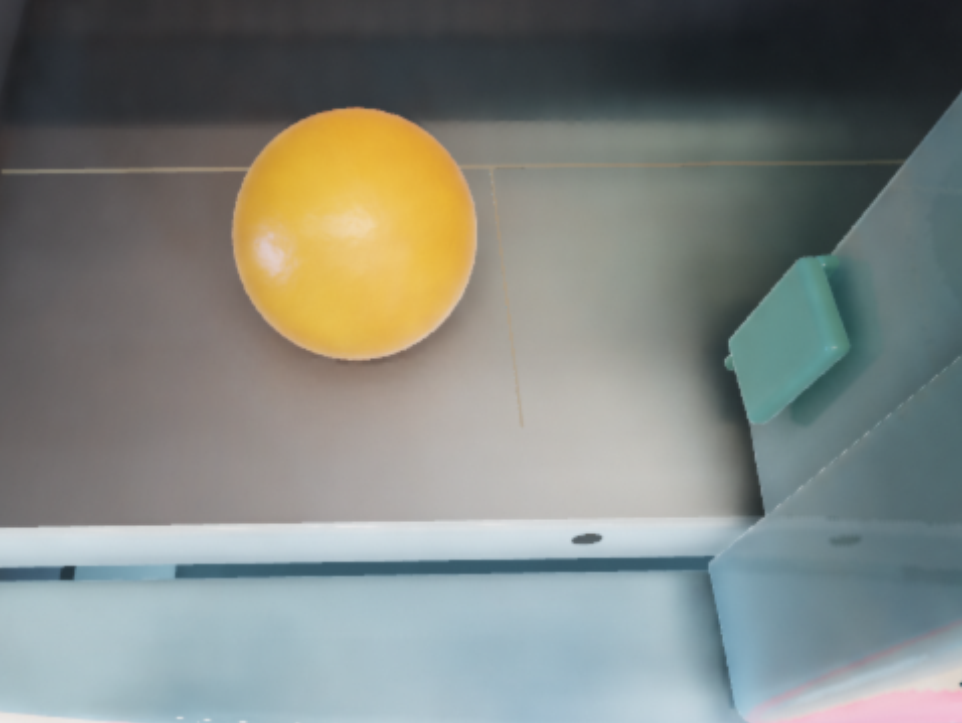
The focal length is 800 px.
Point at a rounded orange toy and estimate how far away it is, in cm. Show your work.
Location: (369, 194)
Edges: (354, 109), (354, 359)
Size in the image = 359 - 109 = 250 px
Real size ≈ 4.7 cm
Depth = focal length · real size / size in the image = 800 · 4.7 / 250 = 15.0 cm
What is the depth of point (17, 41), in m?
0.226
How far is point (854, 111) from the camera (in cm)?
21.8
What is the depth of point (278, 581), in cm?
17.5
